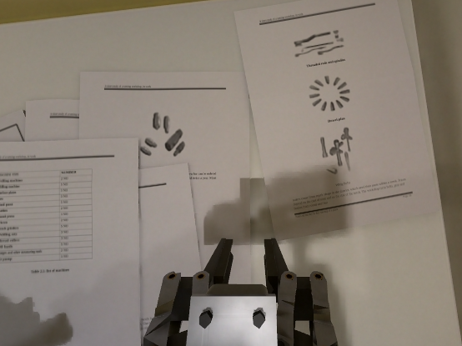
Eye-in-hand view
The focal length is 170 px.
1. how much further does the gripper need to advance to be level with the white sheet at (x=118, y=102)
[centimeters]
Approx. 5.5 centimeters.
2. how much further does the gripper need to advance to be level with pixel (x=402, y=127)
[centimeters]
Approx. 5.5 centimeters.
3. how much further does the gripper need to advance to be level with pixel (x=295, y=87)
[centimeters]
Approx. 5.9 centimeters.
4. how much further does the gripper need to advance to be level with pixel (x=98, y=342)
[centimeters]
Approx. 0.6 centimeters.
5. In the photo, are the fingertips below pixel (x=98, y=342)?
No.
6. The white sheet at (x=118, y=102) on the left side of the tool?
yes
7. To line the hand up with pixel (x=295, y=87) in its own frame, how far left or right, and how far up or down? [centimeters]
Right: 5.8 centimeters, up: 18.0 centimeters.
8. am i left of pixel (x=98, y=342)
no
